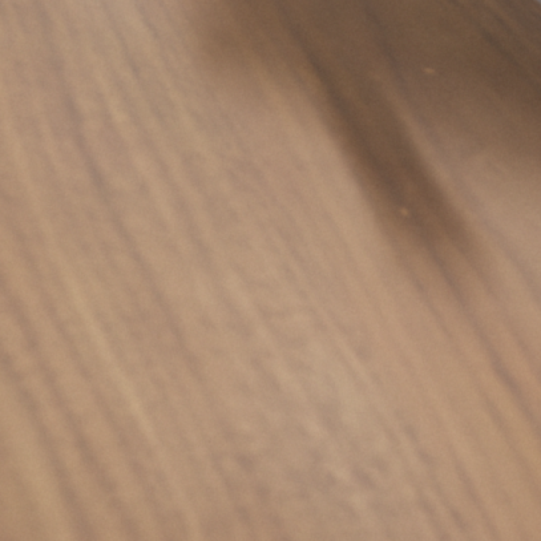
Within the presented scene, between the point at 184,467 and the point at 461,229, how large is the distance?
8.9cm

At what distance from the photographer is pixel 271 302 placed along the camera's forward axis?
21.6cm

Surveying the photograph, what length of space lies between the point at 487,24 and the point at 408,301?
0.130 meters

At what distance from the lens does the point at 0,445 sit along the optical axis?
17.9cm

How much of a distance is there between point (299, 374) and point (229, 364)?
1.2cm

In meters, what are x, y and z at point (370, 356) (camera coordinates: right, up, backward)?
(0.017, -0.015, -0.208)

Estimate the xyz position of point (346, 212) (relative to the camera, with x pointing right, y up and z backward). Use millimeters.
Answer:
(15, 12, -242)

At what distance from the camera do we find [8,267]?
0.694 ft

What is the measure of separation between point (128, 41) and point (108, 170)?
5.7 cm

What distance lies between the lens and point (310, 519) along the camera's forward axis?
0.583 ft

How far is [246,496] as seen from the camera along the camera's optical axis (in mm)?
179

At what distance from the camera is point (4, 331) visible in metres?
0.198

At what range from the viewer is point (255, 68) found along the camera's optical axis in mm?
285

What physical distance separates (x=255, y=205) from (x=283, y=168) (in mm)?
16

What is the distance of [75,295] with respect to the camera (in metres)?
0.208

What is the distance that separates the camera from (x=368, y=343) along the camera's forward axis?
0.693ft

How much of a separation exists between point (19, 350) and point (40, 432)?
0.019 metres

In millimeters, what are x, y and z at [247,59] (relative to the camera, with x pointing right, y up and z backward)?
(-5, 51, -288)
